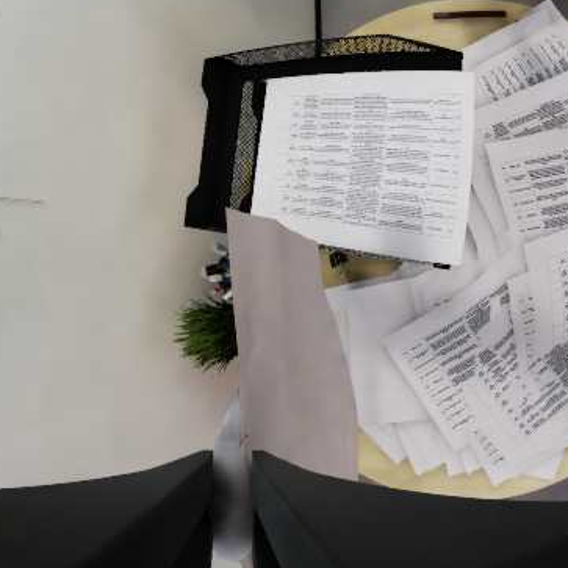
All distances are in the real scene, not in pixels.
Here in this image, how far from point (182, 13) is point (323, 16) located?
64.6 cm

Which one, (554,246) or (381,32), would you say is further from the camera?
(381,32)

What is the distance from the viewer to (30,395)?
0.45 meters

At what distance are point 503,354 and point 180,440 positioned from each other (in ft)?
1.98

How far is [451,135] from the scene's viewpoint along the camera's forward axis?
38.4cm

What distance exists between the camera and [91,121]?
0.48 metres

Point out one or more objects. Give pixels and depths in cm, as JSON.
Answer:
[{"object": "white printed sheet", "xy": [523, 171], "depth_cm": 43.6}]

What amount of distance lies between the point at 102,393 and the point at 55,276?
0.21m

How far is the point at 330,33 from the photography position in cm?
102.5

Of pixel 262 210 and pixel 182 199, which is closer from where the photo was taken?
pixel 262 210

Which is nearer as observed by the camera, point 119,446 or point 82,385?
point 82,385

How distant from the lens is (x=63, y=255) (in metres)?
0.48

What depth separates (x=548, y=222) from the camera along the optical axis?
1.398 ft

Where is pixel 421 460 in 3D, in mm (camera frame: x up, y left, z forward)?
(-277, -217, 550)

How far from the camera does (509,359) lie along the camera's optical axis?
475 millimetres

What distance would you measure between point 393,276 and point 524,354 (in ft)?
0.72

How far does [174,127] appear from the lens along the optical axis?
2.029ft

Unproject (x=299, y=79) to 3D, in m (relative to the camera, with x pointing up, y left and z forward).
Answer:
(0.267, -0.026, 0.468)
